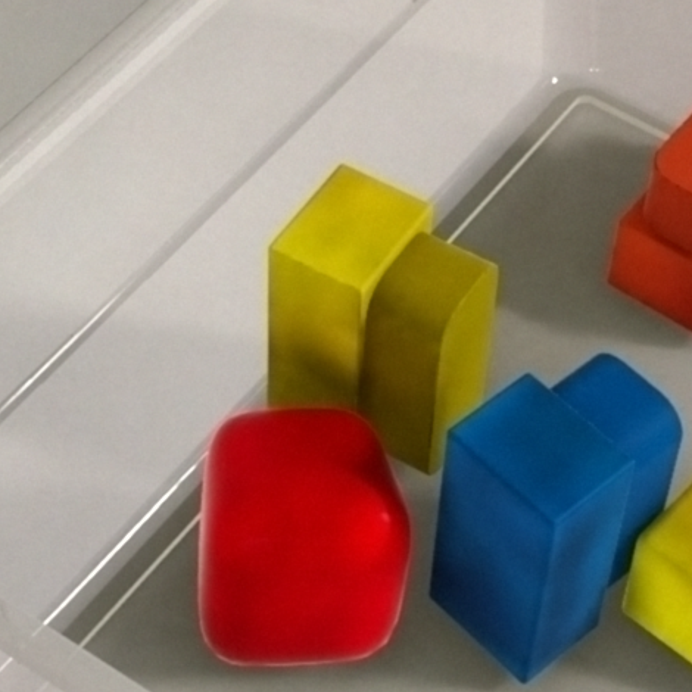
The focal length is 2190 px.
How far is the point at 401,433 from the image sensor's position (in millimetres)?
500

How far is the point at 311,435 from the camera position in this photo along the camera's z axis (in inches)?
18.36

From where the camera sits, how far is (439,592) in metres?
0.49

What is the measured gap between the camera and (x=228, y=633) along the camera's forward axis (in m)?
0.46

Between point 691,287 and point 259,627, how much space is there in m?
0.15

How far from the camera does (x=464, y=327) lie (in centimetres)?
48.1

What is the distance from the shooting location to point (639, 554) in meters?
0.47

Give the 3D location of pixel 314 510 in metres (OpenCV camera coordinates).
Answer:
(-0.006, 0.034, 0.449)

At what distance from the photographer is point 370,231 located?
18.89 inches

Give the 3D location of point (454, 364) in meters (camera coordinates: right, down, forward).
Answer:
(0.024, 0.004, 0.486)

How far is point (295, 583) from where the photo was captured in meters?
0.45

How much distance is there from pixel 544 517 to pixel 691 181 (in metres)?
0.12

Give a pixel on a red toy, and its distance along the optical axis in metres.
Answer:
[298,502], 0.449 metres

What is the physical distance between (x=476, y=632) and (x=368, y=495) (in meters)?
0.05

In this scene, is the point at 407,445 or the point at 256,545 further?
the point at 407,445

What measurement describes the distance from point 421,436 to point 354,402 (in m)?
0.02

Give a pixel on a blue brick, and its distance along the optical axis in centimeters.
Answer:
[595, 489], 43.8 centimeters
